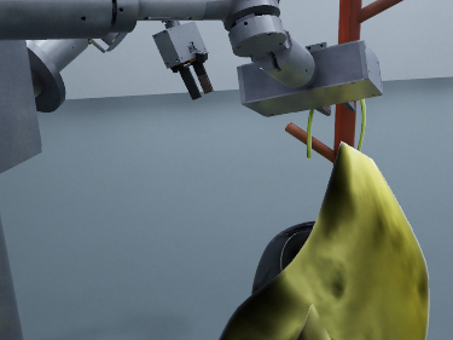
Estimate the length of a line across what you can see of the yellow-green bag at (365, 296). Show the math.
Actual span ≈ 23.4 cm
Opposite edges: (298, 253), (427, 336)
Span in the image = sqrt((427 - 298)^2 + (336 - 253)^2) = 153 px
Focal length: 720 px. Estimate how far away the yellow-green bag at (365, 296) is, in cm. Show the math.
Depth = focal length * actual span / span in the image = 720 * 23.4 / 153 = 110.1 cm
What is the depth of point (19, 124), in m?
1.16
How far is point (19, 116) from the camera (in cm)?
115.9
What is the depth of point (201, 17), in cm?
62.9
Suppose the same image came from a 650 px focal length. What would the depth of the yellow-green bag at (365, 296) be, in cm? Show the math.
Depth = focal length * actual span / span in the image = 650 * 23.4 / 153 = 99.4 cm
